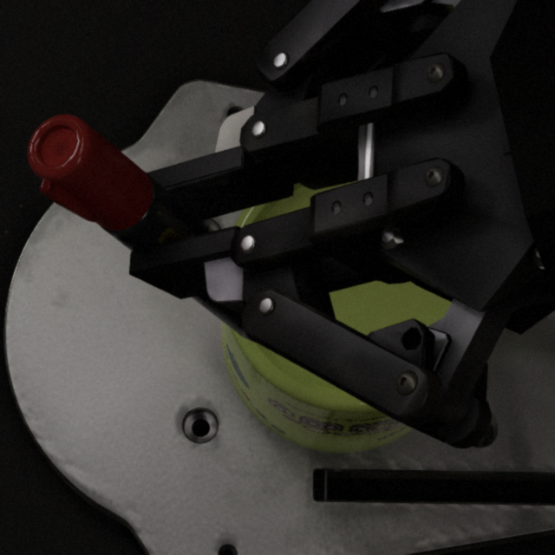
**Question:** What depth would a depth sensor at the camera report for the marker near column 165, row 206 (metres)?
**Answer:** 0.526 metres.

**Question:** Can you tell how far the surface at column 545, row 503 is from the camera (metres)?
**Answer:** 0.742 metres.

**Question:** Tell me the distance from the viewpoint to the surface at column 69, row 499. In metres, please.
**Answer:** 0.759 metres.

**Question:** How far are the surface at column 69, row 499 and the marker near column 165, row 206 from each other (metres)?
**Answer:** 0.258 metres.

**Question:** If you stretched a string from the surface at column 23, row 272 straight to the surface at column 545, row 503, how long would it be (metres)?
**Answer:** 0.206 metres.

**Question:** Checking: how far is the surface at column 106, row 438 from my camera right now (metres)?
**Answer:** 0.744 metres.

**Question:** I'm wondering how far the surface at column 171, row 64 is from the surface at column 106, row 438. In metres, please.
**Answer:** 0.149 metres.

